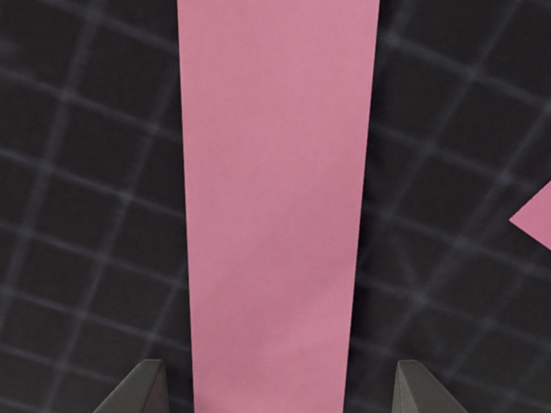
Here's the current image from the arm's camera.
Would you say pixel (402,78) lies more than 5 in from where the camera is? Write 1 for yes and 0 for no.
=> 0
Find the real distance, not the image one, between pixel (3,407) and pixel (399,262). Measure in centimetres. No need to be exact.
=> approx. 6 cm
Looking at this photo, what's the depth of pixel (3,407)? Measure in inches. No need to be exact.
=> approx. 4 in
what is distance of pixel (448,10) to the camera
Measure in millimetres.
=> approx. 83 mm
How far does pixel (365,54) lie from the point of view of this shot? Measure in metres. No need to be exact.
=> approx. 0.08 m
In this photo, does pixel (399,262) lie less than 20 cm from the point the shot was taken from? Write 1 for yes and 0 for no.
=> 1
